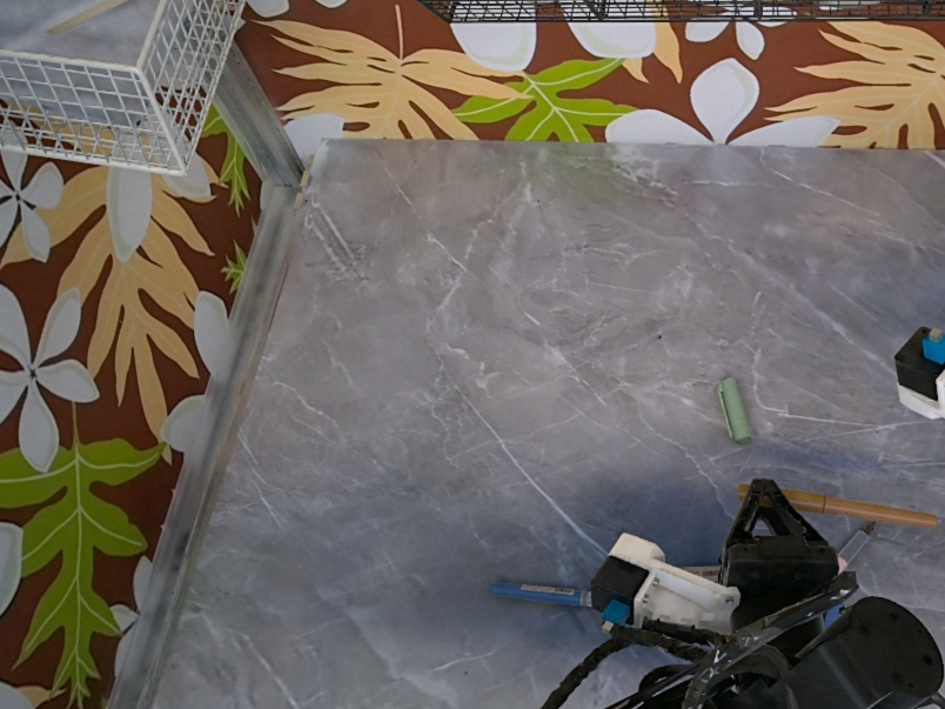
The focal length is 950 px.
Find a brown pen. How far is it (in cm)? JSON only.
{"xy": [902, 516], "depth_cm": 64.0}
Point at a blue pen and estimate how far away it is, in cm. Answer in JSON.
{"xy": [560, 595], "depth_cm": 75.6}
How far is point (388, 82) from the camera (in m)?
0.92
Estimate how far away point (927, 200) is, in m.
0.89
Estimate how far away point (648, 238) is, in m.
0.90
